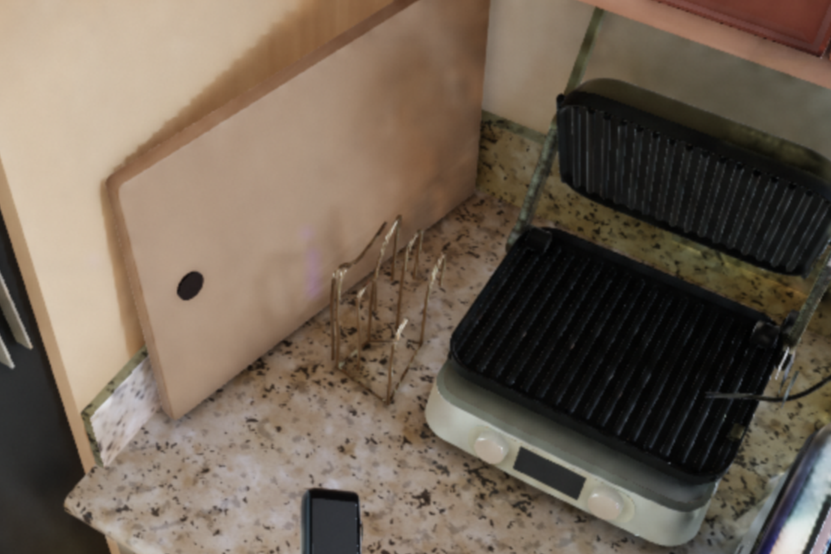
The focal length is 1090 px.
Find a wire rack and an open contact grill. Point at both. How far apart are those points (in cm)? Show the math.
Wire rack: pixel (338, 347), depth ≈ 113.5 cm
Open contact grill: pixel (603, 358), depth ≈ 107.1 cm
Offset across the image ≈ 26.2 cm
Depth offset = 113.5 − 107.1 = 6.4 cm
Straight-line distance = √(offset across the image² + depth offset²) = √(26.2² + 6.4²) = 27.0 cm
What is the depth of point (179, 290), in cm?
100.3
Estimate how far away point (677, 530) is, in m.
1.004
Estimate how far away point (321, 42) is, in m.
1.120
